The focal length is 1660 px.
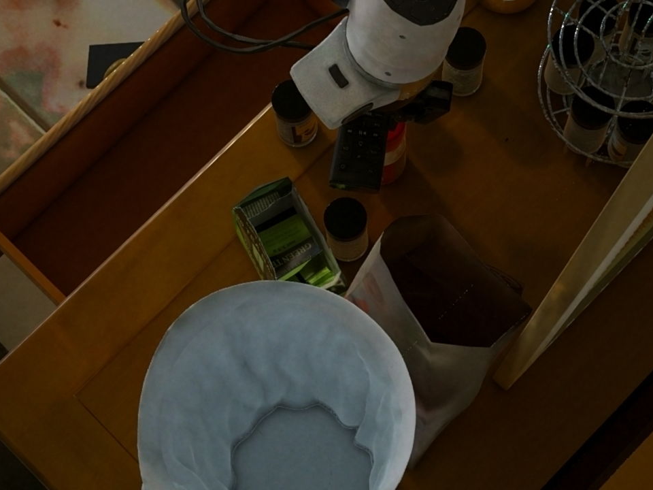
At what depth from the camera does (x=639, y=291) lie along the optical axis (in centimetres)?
174.8

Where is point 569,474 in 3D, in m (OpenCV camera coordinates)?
(0.379, 0.357, 2.582)

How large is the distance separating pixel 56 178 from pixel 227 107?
233 mm

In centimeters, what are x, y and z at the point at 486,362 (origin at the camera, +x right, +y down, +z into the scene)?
(14.5, 10.6, 150.3)

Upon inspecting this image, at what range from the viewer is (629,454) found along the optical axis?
2.497 m

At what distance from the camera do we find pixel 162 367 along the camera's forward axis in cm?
142.1

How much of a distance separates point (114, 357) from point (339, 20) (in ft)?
1.857

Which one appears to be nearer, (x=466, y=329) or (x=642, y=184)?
(x=642, y=184)

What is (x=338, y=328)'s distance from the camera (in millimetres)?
1450

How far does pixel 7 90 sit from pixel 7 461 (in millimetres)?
626

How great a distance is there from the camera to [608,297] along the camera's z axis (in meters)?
1.748

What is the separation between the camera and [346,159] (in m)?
1.586

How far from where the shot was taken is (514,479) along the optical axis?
169.8cm

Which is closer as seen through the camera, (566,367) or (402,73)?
(402,73)

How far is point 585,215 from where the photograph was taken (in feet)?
5.819

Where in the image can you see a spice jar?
(305,131)

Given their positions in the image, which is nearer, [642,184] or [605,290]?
[642,184]

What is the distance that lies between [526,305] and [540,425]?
255 millimetres
